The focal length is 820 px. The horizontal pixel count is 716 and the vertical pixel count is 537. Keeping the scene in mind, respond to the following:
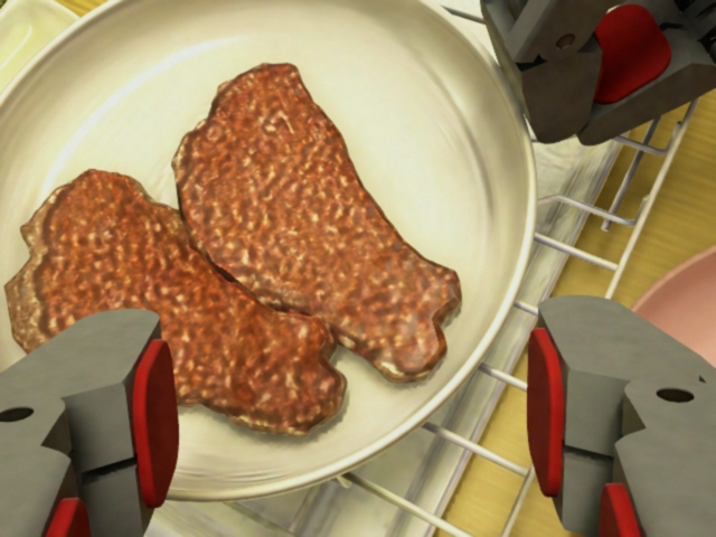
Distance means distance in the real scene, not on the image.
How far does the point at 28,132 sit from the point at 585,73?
0.707 feet

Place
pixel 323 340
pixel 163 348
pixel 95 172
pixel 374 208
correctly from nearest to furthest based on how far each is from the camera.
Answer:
pixel 163 348, pixel 323 340, pixel 374 208, pixel 95 172

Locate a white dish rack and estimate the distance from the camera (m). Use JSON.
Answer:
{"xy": [636, 162], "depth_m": 0.339}

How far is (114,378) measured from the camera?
0.154m

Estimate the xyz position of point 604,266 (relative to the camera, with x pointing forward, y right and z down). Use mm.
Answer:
(293, 88, -1)

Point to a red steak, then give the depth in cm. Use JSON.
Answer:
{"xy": [260, 165], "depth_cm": 30.7}

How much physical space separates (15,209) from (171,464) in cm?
18.2

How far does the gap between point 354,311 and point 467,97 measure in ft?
0.316

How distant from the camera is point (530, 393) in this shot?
18.2 cm

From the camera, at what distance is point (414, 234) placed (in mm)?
303

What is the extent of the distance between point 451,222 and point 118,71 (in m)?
0.156

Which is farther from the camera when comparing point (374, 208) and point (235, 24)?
point (235, 24)

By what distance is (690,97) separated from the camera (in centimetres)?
29.0

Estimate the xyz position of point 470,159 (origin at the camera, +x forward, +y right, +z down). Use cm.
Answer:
(30.9, 4.2, -4.1)

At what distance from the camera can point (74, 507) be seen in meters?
0.115

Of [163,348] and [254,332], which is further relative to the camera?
[254,332]

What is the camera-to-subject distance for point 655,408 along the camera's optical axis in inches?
5.17

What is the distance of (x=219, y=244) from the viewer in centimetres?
29.8

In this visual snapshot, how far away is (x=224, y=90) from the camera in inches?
12.73
